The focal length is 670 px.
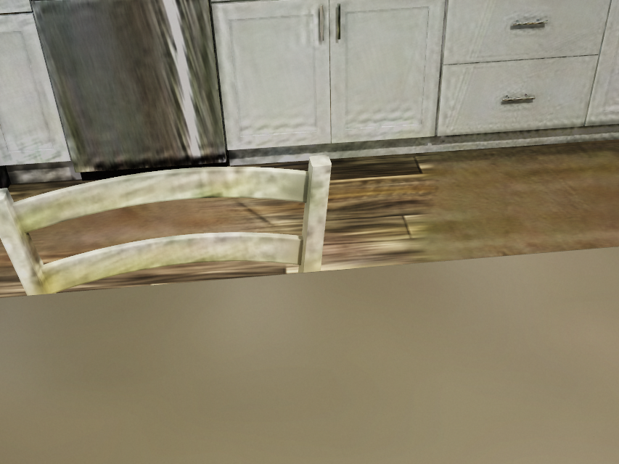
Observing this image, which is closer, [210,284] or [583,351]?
[583,351]

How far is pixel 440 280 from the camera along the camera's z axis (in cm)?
74.6

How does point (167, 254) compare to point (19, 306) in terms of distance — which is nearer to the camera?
point (19, 306)

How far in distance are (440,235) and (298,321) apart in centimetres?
178.8

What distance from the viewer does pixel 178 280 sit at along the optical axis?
224.3 cm

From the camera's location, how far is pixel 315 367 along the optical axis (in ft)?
2.10

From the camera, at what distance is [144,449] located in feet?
1.86

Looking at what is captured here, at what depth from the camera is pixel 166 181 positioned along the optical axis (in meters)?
0.93

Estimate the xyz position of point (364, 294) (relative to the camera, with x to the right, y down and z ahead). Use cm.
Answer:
(5.9, 6.8, 72.9)

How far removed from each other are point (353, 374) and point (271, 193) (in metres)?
0.37

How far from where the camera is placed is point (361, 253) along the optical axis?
234.1 centimetres

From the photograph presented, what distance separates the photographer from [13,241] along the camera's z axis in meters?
0.87

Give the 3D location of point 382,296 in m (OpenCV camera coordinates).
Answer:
(0.078, 0.069, 0.726)

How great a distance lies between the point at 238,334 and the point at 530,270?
1.087ft

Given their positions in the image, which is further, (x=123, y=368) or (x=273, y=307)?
(x=273, y=307)

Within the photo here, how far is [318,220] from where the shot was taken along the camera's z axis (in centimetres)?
92.6

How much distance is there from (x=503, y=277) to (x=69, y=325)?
469mm

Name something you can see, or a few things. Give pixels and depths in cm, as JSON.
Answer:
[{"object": "wooden chair", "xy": [257, 180], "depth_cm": 93.2}]
